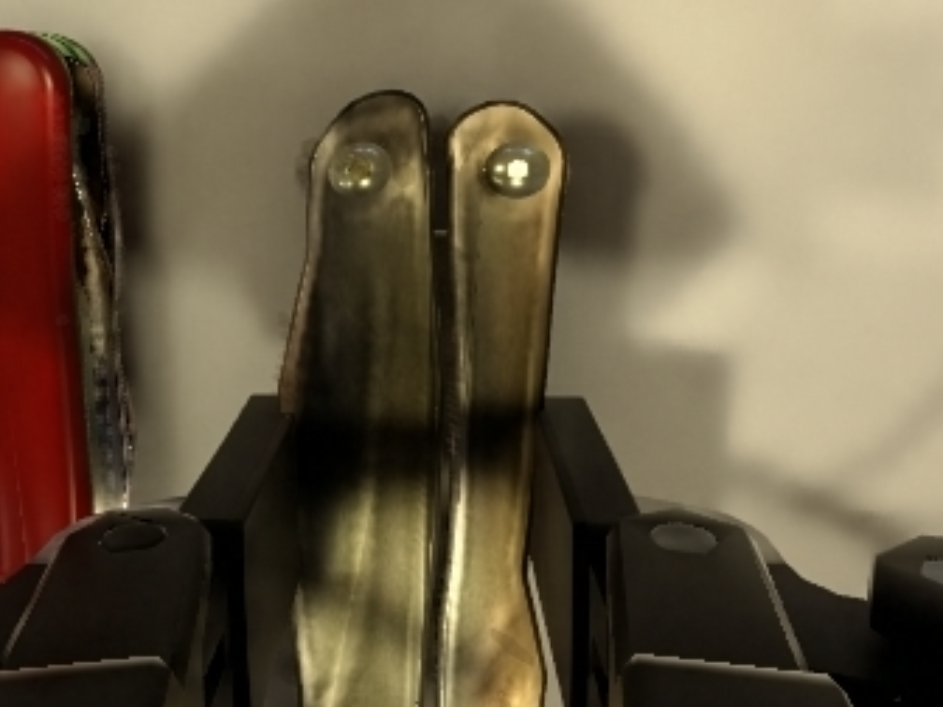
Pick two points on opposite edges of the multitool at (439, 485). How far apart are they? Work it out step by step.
Physical size ≈ 2.8 cm
Edges: (297, 481), (532, 488)
Size in pixels = √((532 - 297)² + (488 - 481)²) = 235 px
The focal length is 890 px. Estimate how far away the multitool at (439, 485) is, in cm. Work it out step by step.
Distance = focal length · physical size / size in pixels = 890 · 2.8 / 235 = 10.6 cm
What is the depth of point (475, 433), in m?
0.107
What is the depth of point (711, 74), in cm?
13.2
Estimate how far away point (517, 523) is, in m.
0.110
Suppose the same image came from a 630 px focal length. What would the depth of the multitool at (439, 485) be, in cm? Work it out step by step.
Distance = focal length · physical size / size in pixels = 630 · 2.8 / 235 = 7.5 cm
